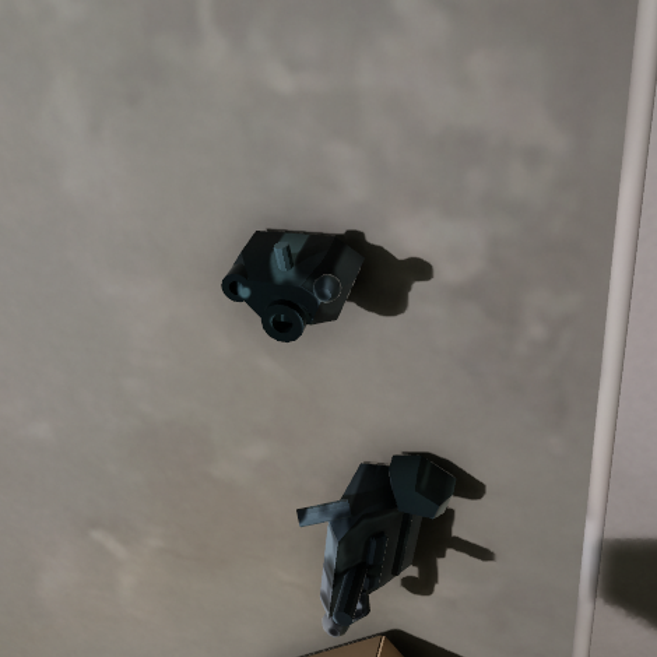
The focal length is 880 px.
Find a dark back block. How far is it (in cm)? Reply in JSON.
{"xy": [271, 281], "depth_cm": 11.5}
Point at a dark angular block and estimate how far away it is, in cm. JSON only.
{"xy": [366, 554], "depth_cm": 13.8}
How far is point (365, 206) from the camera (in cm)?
12.0
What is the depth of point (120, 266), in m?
0.138
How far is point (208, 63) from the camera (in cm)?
11.5
